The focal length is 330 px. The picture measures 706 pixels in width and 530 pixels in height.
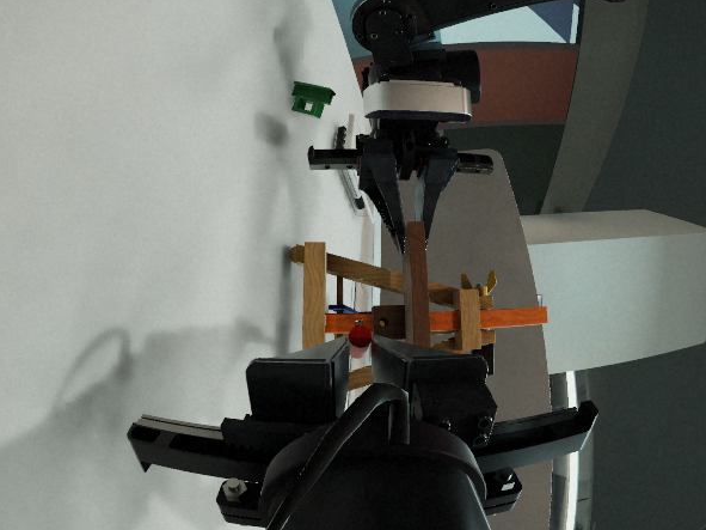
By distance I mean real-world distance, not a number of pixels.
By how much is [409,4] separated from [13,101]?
0.297 m

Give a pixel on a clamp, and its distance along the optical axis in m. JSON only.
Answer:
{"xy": [319, 96], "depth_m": 0.322}

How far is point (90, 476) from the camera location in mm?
85

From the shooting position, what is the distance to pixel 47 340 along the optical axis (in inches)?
3.24

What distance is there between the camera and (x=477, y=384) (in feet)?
0.320

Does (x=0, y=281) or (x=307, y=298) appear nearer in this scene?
(x=0, y=281)

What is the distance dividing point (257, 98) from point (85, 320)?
0.228m

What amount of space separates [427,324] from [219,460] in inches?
7.01

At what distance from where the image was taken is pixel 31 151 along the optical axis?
0.076m

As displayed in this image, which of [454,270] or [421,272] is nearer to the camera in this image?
[421,272]

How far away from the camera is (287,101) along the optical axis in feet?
1.040

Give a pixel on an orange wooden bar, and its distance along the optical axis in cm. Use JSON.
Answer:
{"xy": [486, 320], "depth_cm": 27.2}

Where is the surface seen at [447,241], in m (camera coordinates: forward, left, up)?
(0.686, -0.202, 0.051)

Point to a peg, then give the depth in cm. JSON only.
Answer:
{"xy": [360, 343], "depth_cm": 16.6}

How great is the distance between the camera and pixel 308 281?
10.65 inches

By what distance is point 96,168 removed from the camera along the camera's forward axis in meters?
0.108

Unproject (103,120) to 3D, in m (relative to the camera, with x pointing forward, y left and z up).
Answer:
(0.109, 0.113, 0.066)

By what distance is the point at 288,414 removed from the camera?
0.100 meters

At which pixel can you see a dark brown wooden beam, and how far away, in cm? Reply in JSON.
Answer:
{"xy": [400, 327], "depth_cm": 26.3}

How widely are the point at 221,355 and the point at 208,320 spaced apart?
2.6 centimetres

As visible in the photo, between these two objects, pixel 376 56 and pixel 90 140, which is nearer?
pixel 90 140
